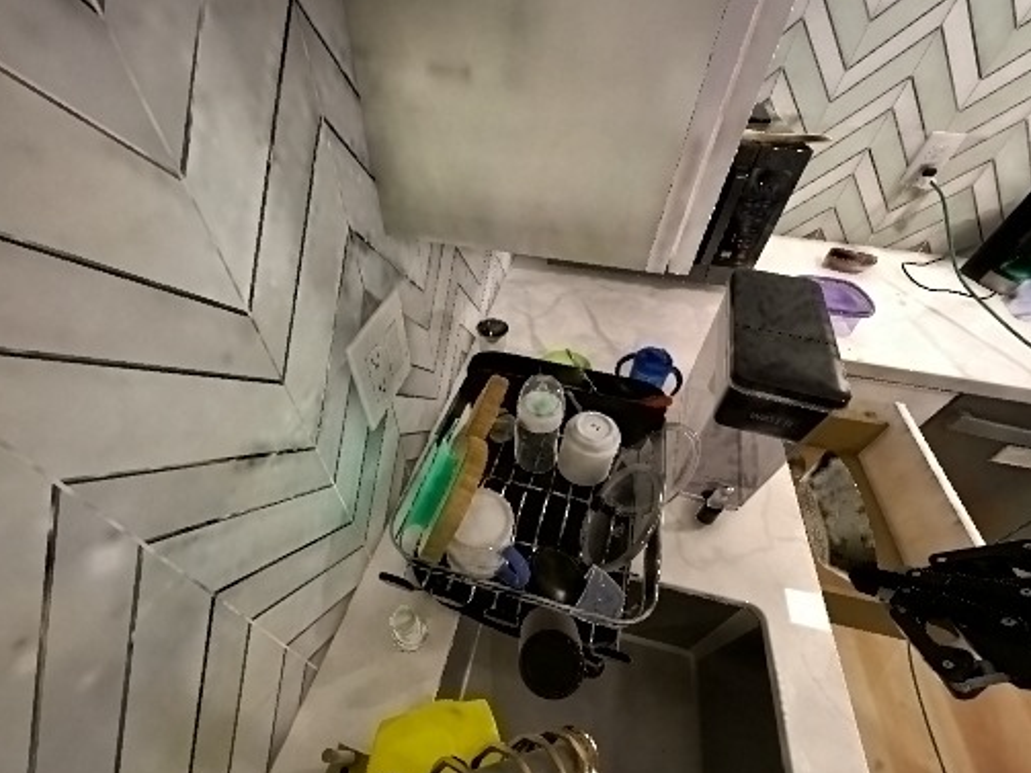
the upturned mug located at (579,460) width: 76 mm
the upturned mug located at (579,460) long side: 110 mm
line length the baby bottle located at (542,443) to the dish rack located at (435,579): 241 mm
